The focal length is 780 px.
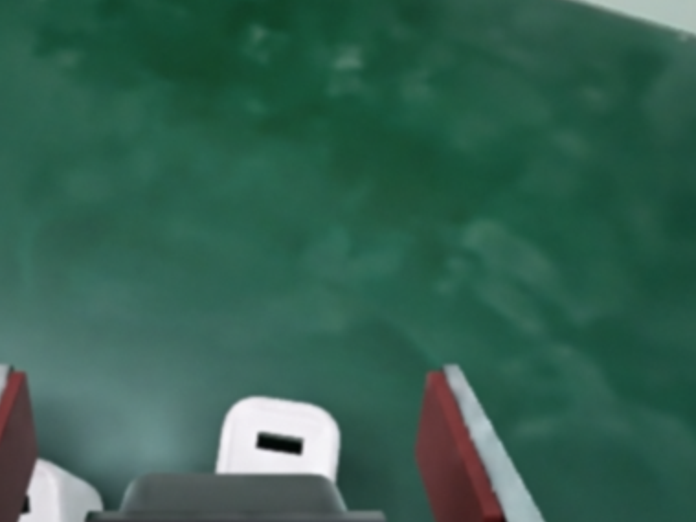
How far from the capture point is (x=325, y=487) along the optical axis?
82 millimetres

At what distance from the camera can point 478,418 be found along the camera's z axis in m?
0.154

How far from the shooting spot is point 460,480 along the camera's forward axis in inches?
5.71

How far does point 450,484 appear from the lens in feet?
0.494

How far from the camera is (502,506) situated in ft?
0.438

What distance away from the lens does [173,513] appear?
0.068 m

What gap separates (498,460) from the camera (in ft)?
0.470

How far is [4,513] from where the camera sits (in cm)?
13.7

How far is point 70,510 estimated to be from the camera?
188 millimetres
